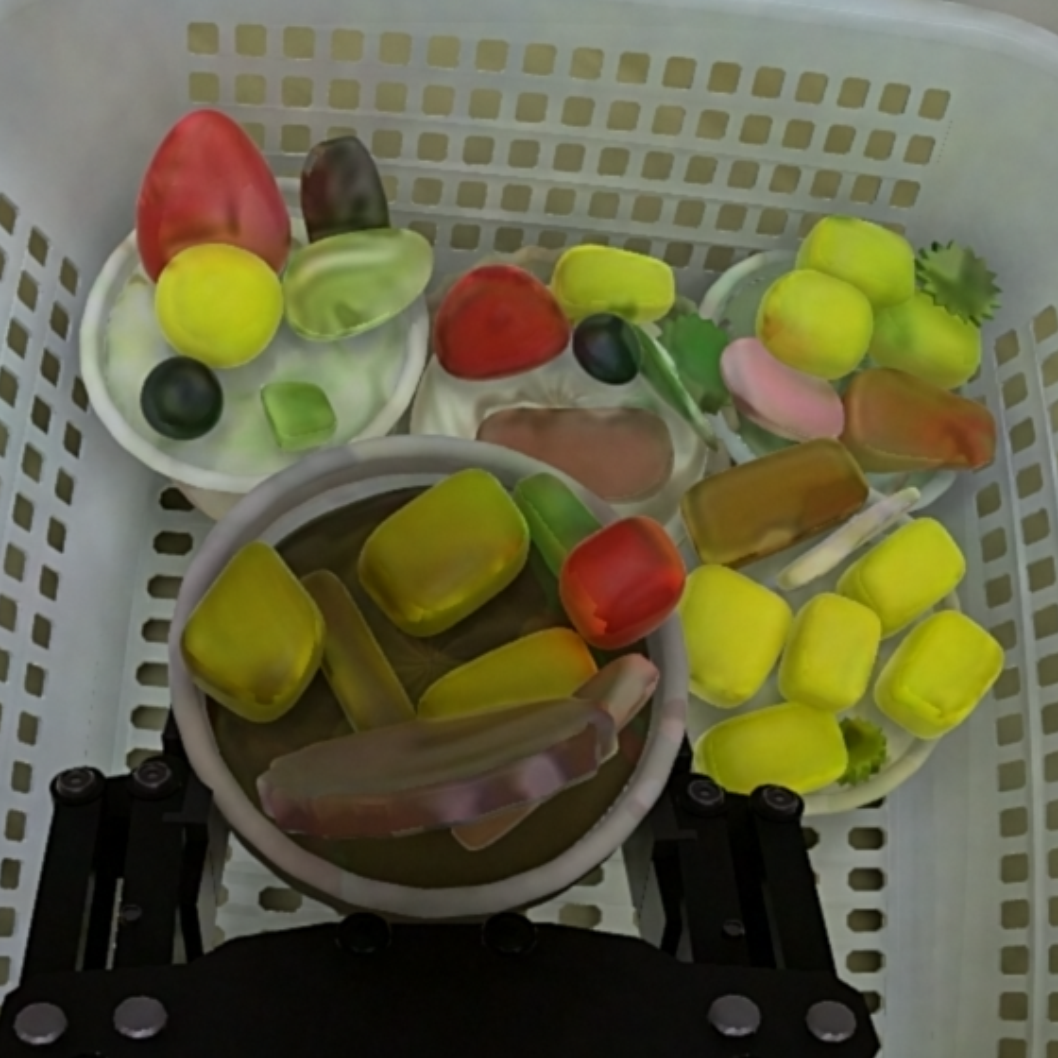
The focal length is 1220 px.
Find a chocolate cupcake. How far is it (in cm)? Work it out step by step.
Pixel: (539, 656)
Edges: (168, 679), (689, 679)
Size in pixels = 689 - 168 = 521 px
True size ≈ 6.8 cm
Distance = focal length * true size / size in pixels = 1220 * 6.8 / 521 = 15.9 cm
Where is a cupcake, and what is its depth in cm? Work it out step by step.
Pixel: (282, 322)
Edges: (182, 492), (346, 136)
Size in pixels = sqrt((346 - 182)^2 + (492 - 136)^2) = 392 px
True size ≈ 7.2 cm
Distance = focal length * true size / size in pixels = 1220 * 7.2 / 392 = 22.4 cm
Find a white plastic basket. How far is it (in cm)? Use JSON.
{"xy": [1043, 201], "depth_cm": 23.7}
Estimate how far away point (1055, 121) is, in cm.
22.7
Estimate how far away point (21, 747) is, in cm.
21.8
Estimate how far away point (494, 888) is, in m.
0.14
